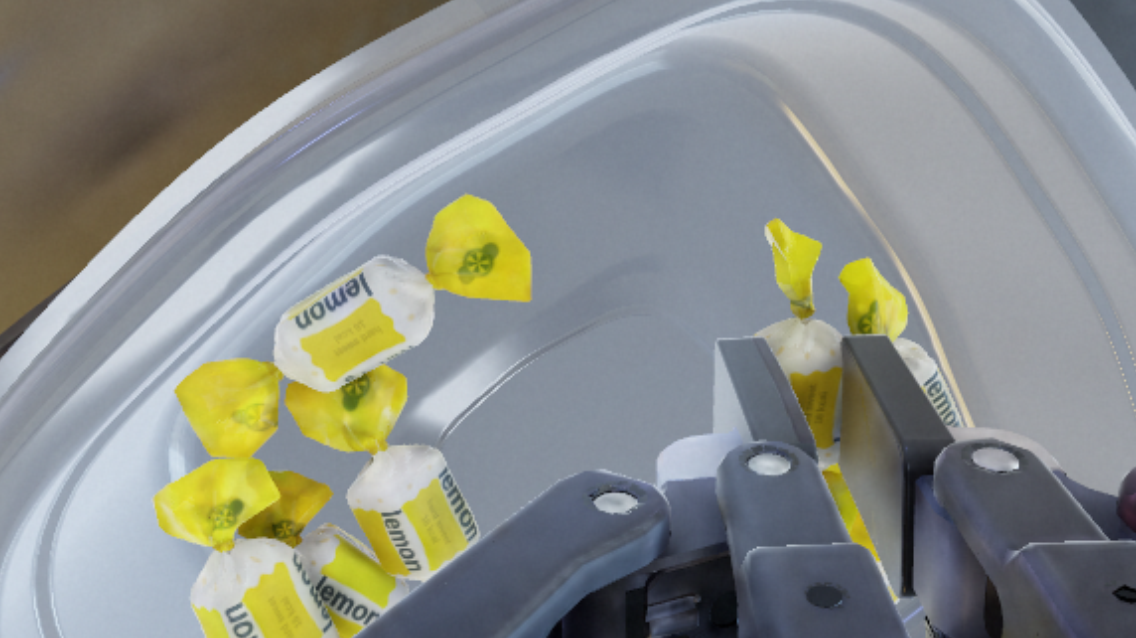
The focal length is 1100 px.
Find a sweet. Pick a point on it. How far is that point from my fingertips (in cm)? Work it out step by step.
Where the fingertips would meet: pixel (800, 395), depth ≈ 17.0 cm
Sweet: pixel (324, 358), depth ≈ 17.0 cm
Ahead = object depth - fingertip depth = 17.0 - 17.0 = 0.0 cm
Right of the fingertips ≈ -7.3 cm
Down from the fingertips ≈ -0.6 cm
Distance = sqrt(ahead^2 + right^2 + down^2) = sqrt(0.0^2 + (-7.3)^2 + (-0.6)^2) = 7.3 cm
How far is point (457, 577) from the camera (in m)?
0.105
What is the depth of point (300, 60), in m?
0.883
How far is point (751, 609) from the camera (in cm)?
9.7
